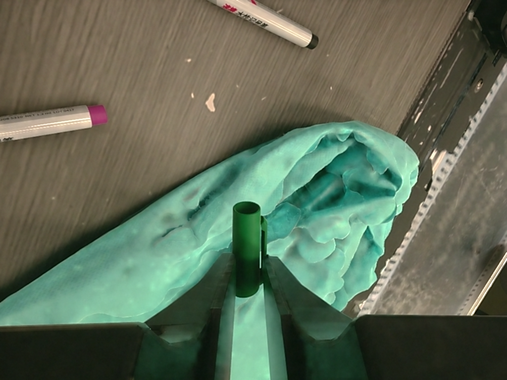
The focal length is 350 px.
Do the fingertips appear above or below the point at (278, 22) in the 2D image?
below

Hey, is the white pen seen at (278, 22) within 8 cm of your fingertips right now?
no

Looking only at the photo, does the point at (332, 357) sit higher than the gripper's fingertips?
no

